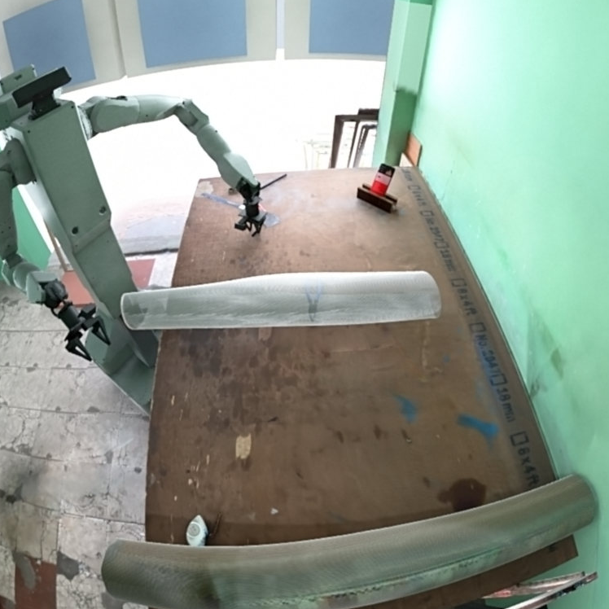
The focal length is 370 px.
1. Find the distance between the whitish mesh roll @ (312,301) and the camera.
Approx. 44 inches.
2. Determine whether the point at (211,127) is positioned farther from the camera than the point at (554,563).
Yes.
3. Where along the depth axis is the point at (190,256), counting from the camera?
Approx. 57 inches.
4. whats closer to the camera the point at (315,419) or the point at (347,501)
The point at (347,501).
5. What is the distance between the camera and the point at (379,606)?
Approx. 27 inches.
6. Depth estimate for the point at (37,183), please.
Approx. 35 inches.
